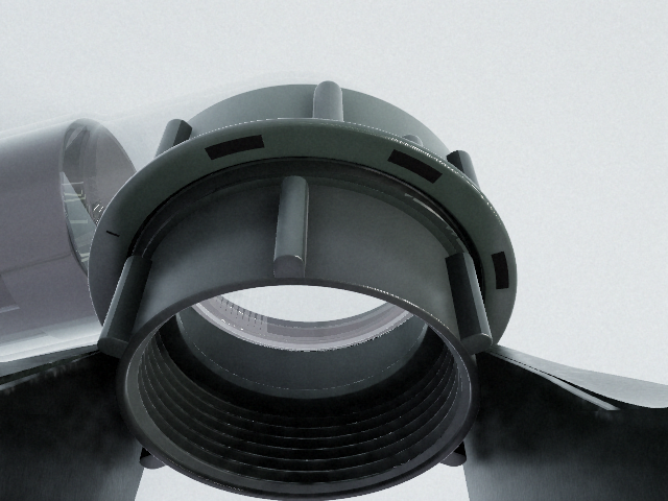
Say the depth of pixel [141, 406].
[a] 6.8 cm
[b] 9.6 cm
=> [b] 9.6 cm
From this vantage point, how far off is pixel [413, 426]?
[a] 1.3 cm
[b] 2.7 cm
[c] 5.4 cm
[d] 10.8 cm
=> [d] 10.8 cm
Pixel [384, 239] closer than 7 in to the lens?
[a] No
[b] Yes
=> [b] Yes
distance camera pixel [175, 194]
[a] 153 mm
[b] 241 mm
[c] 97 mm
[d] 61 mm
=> [c] 97 mm
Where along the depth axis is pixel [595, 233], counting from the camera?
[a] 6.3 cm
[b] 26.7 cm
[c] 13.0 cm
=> [b] 26.7 cm
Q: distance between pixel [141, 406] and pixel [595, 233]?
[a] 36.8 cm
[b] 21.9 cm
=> [b] 21.9 cm
